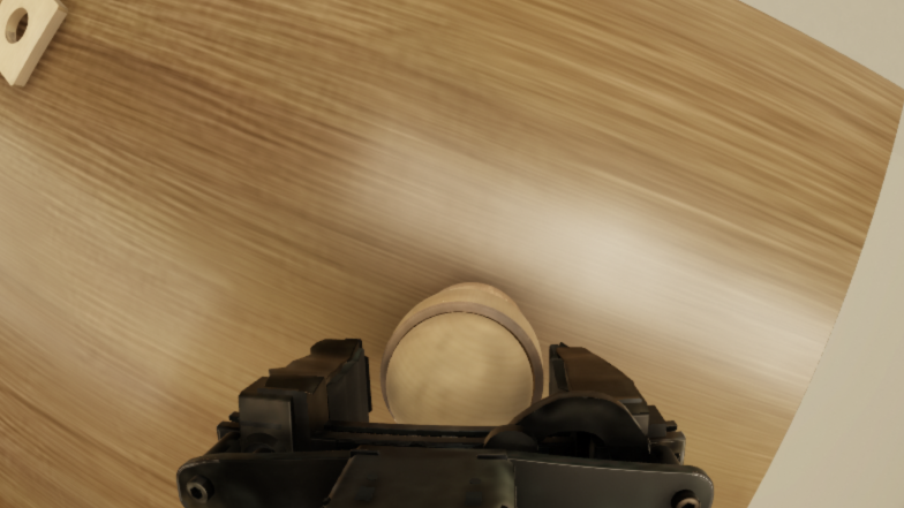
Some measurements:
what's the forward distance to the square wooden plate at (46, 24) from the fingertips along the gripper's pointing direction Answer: Around 5.4 cm forward.
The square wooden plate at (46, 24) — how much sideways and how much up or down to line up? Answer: Roughly 20.1 cm to the left and 13.4 cm up.
